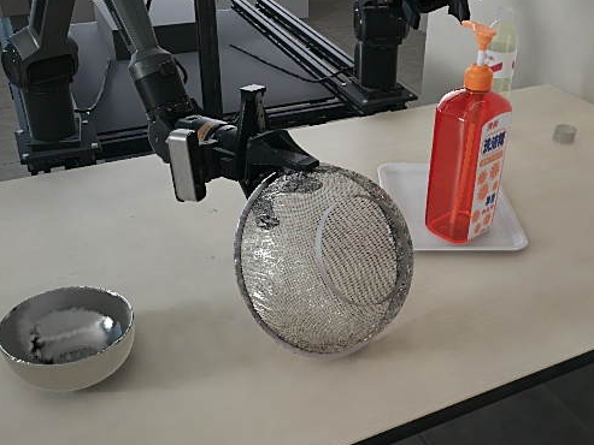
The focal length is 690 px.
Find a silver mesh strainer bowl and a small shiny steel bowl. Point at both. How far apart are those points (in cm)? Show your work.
Silver mesh strainer bowl: at (323, 352), depth ≈ 74.6 cm
Small shiny steel bowl: at (71, 349), depth ≈ 76.0 cm
Difference in the image plane ≈ 27.8 cm
Depth difference = 76.0 − 74.6 = 1.4 cm
Distance = √(difference in the image plane² + depth difference²) = √(27.8² + 1.4²) = 27.8 cm
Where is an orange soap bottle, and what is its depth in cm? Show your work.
Location: (457, 208)
Edges: (451, 242), (488, 26)
Apparent span = √((488 − 451)² + (242 − 26)²) = 219 px
Physical span ≈ 28.9 cm
Depth = focal length × physical span ÷ apparent span = 690 × 28.9 ÷ 219 = 91.1 cm
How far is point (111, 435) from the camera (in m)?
0.665
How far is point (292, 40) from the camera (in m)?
1.636
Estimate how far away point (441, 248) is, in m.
0.932
